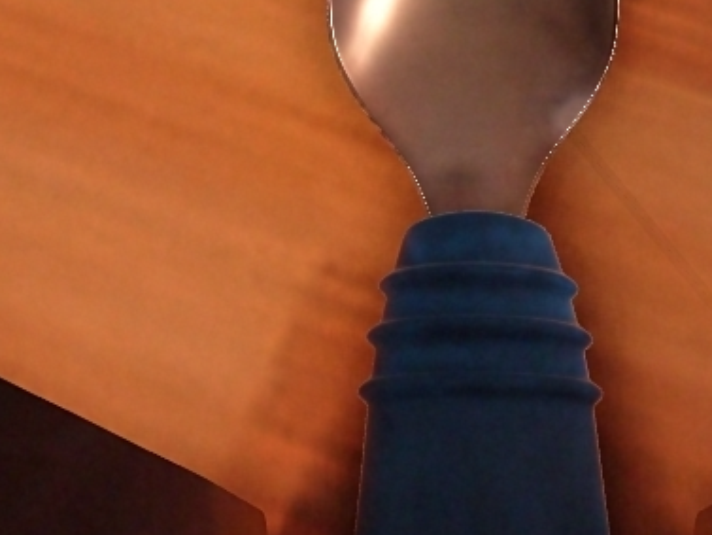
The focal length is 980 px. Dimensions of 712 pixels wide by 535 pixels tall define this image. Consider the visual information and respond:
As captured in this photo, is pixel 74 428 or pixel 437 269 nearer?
pixel 74 428

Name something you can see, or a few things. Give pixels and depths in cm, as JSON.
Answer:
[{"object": "spoon", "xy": [490, 356], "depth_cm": 7.8}]

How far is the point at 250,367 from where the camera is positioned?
3.76 inches

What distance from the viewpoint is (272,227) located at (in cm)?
10.0

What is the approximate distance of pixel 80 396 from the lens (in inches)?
3.80

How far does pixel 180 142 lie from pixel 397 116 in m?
0.023

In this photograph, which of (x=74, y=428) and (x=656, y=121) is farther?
(x=656, y=121)

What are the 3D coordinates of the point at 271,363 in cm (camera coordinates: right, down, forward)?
(-0.8, 0.9, 9.5)

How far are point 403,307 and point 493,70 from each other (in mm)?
31

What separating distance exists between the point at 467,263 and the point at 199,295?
30 millimetres

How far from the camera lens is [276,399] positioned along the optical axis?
9.4 centimetres

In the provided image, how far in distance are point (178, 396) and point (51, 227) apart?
0.073 feet

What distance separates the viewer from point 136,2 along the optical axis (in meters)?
0.110

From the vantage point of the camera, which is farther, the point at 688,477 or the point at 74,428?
the point at 688,477

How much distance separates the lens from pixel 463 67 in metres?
0.101

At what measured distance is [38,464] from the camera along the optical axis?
0.143ft

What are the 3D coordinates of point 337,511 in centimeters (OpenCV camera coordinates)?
(-0.2, 2.2, 9.0)

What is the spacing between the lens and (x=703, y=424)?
0.089 metres
